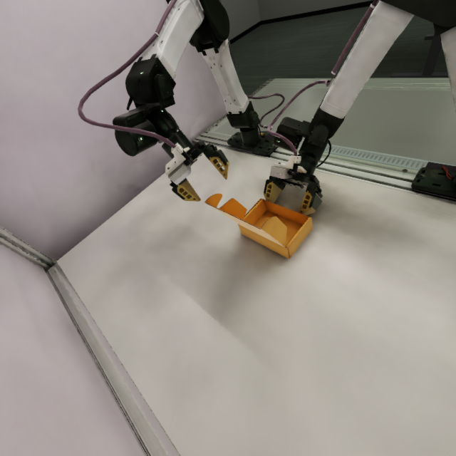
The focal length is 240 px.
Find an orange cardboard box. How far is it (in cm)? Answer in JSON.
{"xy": [292, 227], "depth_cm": 59.0}
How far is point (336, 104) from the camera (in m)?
0.47
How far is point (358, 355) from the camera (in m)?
0.39
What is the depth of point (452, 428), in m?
0.31
